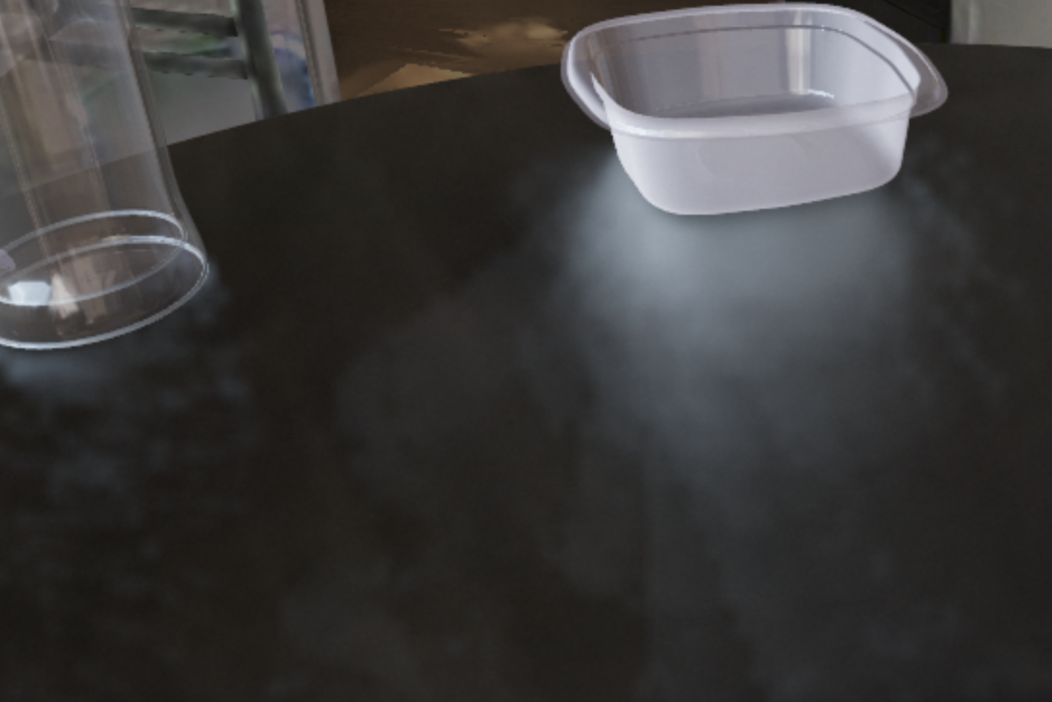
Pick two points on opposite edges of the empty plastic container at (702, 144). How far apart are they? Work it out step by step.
Real span: about 16.3 cm
Edges: (595, 123), (945, 84)
Span in pixels = sqrt((945 - 595)^2 + (123 - 84)^2) = 352 px
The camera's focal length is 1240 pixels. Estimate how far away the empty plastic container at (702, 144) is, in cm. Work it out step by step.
Depth = focal length * real span / span in pixels = 1240 * 16.3 / 352 = 57.4 cm
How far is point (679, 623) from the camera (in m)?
0.36
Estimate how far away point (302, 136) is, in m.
0.71
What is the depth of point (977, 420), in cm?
43.1
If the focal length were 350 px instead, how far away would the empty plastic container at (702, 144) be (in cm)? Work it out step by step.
Depth = focal length * real span / span in pixels = 350 * 16.3 / 352 = 16.2 cm
